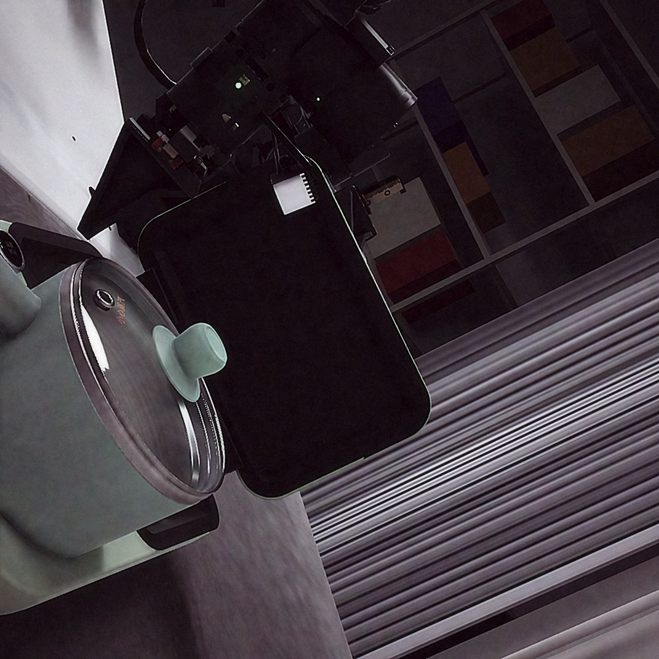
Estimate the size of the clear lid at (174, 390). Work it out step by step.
Actual span ≈ 15.2 cm
Opposite edges: (108, 258), (221, 484)
Apparent span = sqrt((221 - 108)^2 + (484 - 258)^2) = 253 px
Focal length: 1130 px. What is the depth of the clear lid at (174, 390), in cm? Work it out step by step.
Distance from the camera = focal length * actual span / apparent span = 1130 * 15.2 / 253 = 67.9 cm
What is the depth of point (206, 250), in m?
0.959
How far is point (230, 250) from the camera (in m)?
0.956
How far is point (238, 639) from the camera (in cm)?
99.2
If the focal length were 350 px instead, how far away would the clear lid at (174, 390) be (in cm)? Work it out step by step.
Distance from the camera = focal length * actual span / apparent span = 350 * 15.2 / 253 = 21.0 cm
